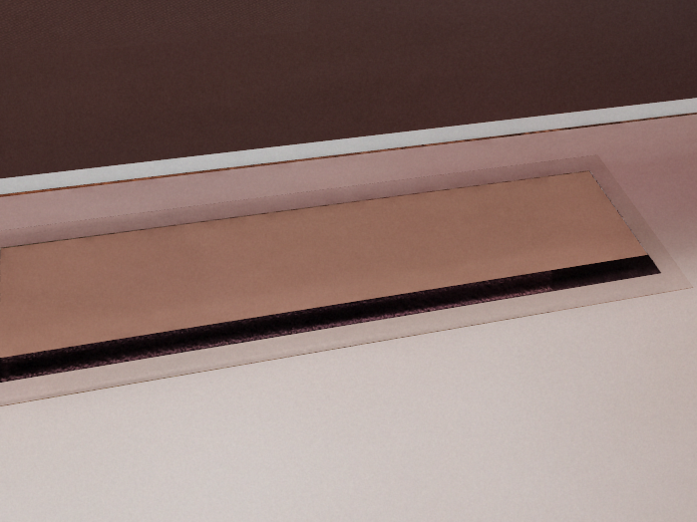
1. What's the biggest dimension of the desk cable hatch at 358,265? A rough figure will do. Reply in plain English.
It's 0.37 m long.
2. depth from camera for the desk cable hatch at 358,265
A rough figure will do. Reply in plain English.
Around 0.48 m.
